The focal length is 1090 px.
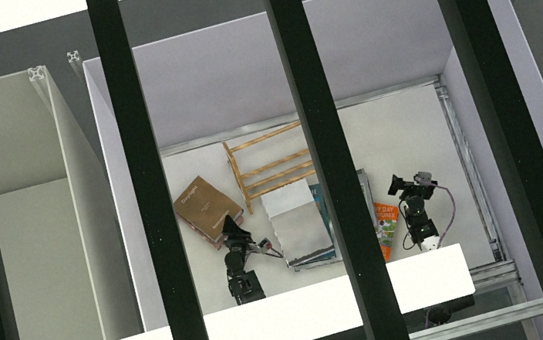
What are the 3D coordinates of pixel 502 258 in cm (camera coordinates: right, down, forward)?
(82.7, 31.6, 389.5)

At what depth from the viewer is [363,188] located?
3.846 meters

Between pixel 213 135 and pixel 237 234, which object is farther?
pixel 213 135

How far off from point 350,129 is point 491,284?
2.474 feet

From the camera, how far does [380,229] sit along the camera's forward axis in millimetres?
3840

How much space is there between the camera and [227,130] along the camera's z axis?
4.022 meters

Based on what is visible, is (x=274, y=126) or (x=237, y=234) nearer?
(x=237, y=234)

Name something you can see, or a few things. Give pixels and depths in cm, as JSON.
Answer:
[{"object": "wooden rack", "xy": [228, 154], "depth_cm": 375.3}, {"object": "brown book", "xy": [201, 198], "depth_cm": 384.3}]

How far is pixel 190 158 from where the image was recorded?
3.980 metres

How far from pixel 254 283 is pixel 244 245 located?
316 millimetres

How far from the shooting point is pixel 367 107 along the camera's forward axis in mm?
4027

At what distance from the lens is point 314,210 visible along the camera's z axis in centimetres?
380.3

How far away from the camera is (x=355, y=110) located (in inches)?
158.42

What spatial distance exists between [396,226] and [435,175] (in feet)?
0.784

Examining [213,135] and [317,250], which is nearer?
[317,250]

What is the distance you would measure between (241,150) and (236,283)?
0.689 metres

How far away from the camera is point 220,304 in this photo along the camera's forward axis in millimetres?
3823

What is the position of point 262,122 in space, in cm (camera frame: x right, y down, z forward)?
(-3.3, -17.6, 402.9)
